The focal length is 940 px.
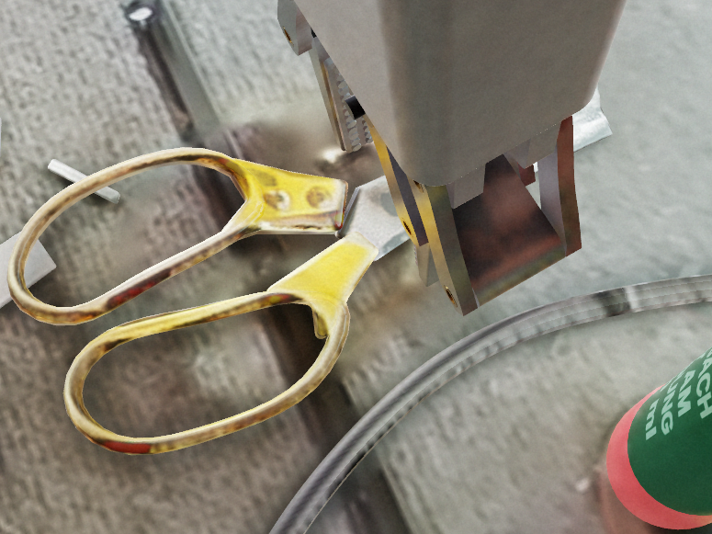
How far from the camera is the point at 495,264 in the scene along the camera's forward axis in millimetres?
215

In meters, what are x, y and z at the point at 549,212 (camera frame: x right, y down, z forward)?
(0.045, -0.013, 0.215)

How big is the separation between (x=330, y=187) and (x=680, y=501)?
139mm

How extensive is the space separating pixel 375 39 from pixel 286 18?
0.11m

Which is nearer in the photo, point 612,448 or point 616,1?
point 616,1

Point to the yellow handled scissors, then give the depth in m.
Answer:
[287,201], 0.291 m

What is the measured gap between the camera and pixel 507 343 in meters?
0.28

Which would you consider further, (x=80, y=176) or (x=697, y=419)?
(x=80, y=176)

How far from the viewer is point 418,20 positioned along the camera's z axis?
11.6cm

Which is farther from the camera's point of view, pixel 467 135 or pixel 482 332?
pixel 482 332

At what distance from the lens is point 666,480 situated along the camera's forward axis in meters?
0.24

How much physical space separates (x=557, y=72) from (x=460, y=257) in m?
0.06

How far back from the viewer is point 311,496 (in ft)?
0.84

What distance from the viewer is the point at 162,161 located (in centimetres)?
29.2

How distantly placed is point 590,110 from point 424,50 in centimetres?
21.6

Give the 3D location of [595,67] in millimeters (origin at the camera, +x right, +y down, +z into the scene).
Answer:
(40, -33, 156)

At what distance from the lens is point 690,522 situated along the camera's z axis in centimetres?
25.5

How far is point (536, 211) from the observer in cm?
21.8
